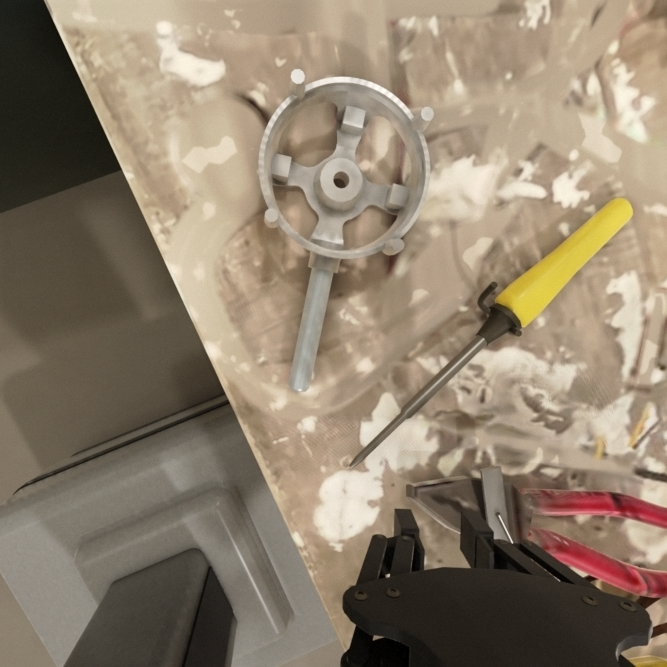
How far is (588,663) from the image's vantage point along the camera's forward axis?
9.8 centimetres

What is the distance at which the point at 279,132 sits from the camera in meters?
0.19

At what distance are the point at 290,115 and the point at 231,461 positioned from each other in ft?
1.98

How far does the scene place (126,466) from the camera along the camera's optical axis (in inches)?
26.35

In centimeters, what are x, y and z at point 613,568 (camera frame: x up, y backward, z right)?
(-13.9, -23.5, 16.6)

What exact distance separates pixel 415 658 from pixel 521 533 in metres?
0.16

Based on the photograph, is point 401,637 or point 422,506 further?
point 422,506

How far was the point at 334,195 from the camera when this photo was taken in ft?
0.68

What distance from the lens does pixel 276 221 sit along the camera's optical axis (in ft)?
0.59

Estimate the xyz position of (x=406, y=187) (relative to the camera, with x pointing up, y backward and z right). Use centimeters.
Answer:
(7.7, -20.9, 3.8)

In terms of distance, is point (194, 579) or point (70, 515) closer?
point (194, 579)

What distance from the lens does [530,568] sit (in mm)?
142

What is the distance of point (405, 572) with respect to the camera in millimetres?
137

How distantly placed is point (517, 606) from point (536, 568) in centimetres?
3.1

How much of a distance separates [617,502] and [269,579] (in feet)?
2.03

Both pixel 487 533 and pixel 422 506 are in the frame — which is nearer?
pixel 487 533

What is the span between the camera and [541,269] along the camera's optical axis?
22.4cm
